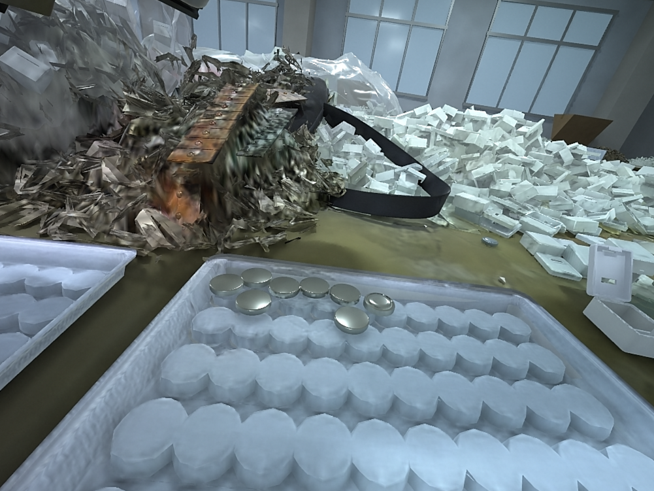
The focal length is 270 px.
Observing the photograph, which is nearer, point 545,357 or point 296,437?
point 296,437

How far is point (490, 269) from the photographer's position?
16.6 cm

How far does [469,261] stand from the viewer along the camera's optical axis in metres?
0.171

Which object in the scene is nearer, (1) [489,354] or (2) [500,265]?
(1) [489,354]

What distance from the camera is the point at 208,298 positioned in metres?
0.096

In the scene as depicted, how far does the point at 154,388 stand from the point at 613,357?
0.167m

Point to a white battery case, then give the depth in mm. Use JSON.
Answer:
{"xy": [613, 321], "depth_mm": 121}

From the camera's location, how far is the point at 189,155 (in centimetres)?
12.8

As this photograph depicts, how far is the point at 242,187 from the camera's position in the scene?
177mm

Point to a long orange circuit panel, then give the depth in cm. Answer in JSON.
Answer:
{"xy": [205, 143], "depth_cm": 13.6}

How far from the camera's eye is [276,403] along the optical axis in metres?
0.064

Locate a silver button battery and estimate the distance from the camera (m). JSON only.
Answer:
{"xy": [350, 325], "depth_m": 0.084}

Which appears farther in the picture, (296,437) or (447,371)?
(447,371)

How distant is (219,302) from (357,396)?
55 millimetres

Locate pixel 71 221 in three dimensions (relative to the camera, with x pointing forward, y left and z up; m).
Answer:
(0.132, 0.124, 0.012)

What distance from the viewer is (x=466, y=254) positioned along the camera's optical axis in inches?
7.11

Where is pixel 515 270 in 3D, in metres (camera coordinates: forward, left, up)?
(0.170, -0.119, -0.016)

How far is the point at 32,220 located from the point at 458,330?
0.659 feet

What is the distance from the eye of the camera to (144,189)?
0.136 m
